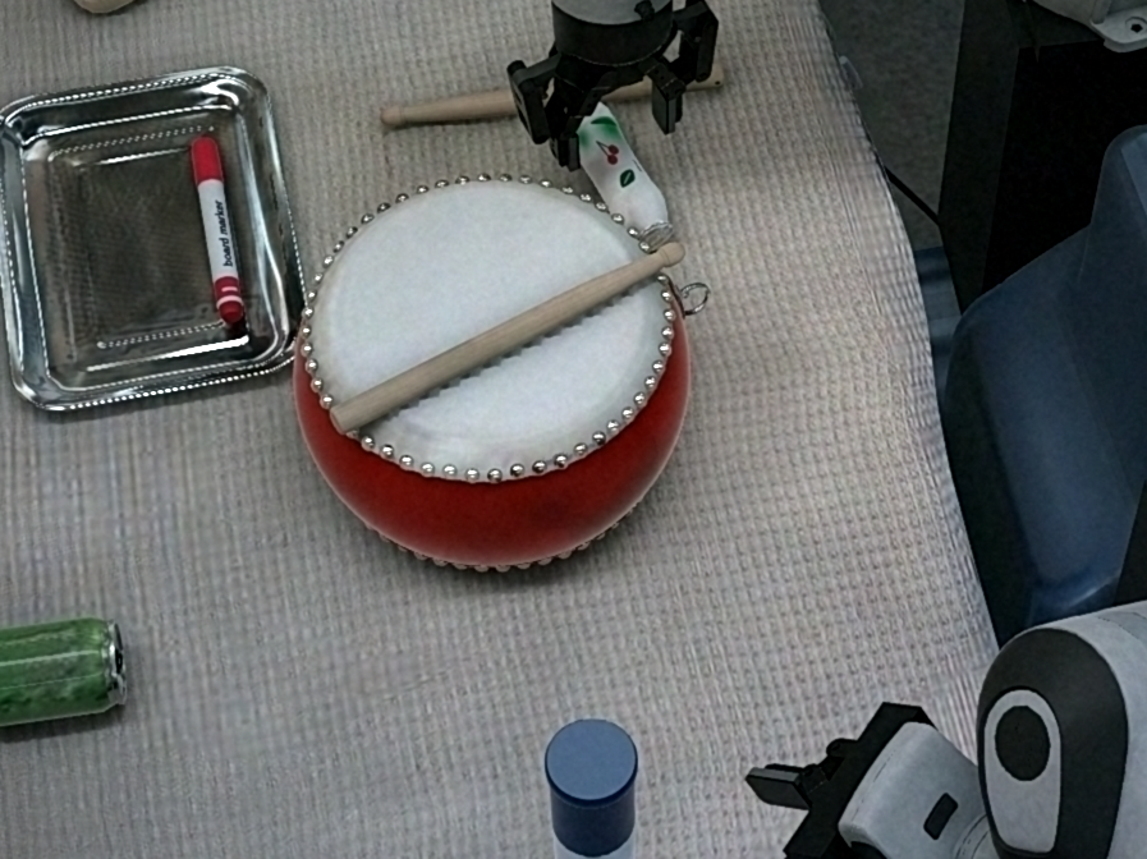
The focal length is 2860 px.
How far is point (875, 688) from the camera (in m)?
1.704
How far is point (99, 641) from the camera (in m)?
1.641
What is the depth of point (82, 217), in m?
1.884
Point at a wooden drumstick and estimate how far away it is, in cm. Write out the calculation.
Pixel: (599, 294)
Edge pixels: (333, 423), (685, 248)
Size in pixels = √((685 − 333)² + (423 − 248)²) = 393 px
Actual size ≈ 23.5 cm
Depth = focal length × actual size / size in pixels = 2860 × 23.5 / 393 = 171.0 cm
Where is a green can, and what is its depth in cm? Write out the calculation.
Pixel: (31, 688)
Edge pixels: (53, 621), (65, 716)
Size in pixels = √((65 − 53)² + (716 − 621)²) = 96 px
Actual size ≈ 5.5 cm
Depth = focal length × actual size / size in pixels = 2860 × 5.5 / 96 = 163.9 cm
